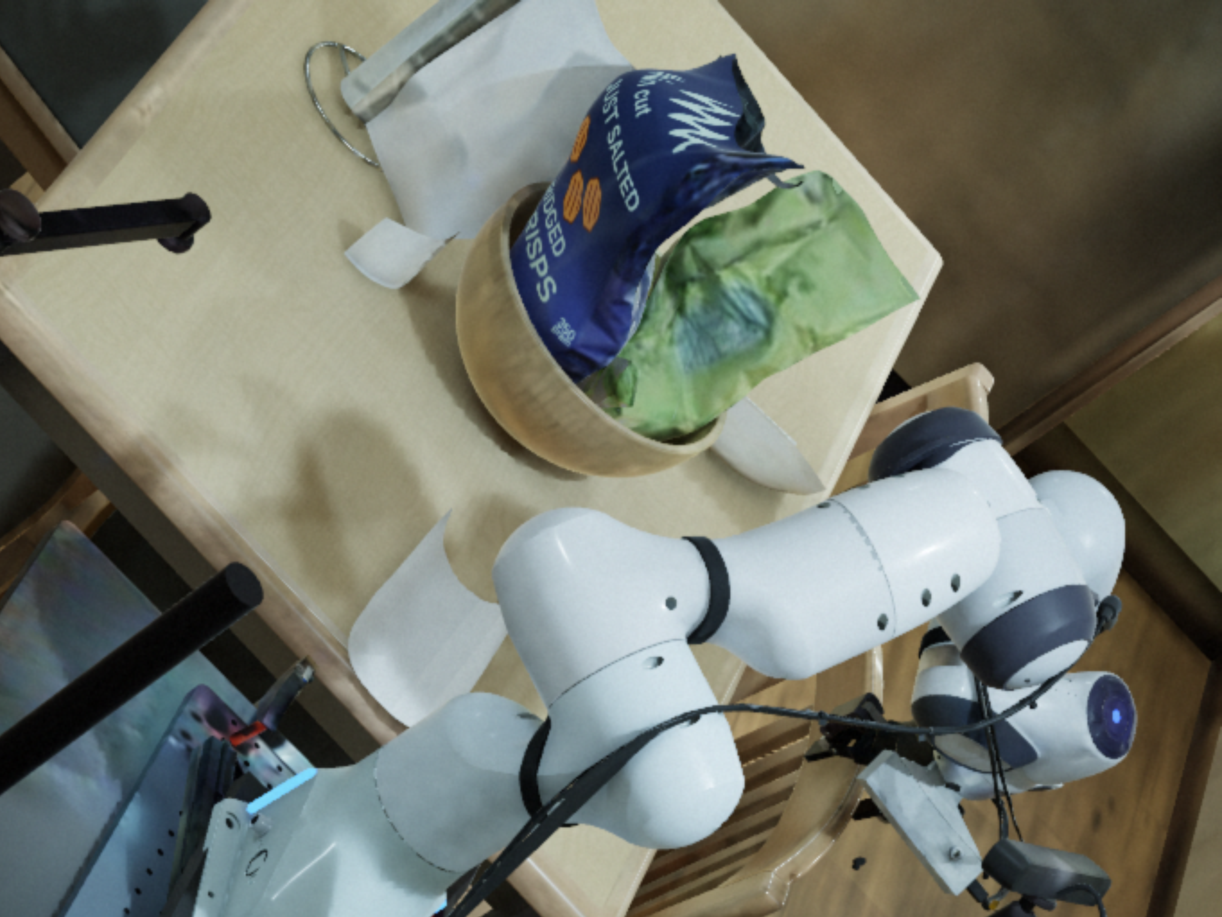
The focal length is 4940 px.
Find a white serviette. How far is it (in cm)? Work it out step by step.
Location: (420, 612)
Edge pixels: (387, 581), (486, 668)
Size in pixels = √((486 − 387)² + (668 − 581)²) = 132 px
Physical size ≈ 11.1 cm
Depth = focal length × physical size ÷ size in pixels = 4940 × 11.1 ÷ 132 = 415.4 cm
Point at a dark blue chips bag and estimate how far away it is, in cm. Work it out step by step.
Location: (614, 207)
Edge pixels: (524, 303), (751, 91)
Size in pixels = √((751 − 524)² + (303 − 91)²) = 311 px
Physical size ≈ 28.2 cm
Depth = focal length × physical size ÷ size in pixels = 4940 × 28.2 ÷ 311 = 447.9 cm
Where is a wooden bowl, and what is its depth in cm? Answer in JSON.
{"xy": [508, 331], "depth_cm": 420.8}
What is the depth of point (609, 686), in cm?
343.0
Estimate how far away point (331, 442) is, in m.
4.13
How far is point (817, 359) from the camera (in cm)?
480.9
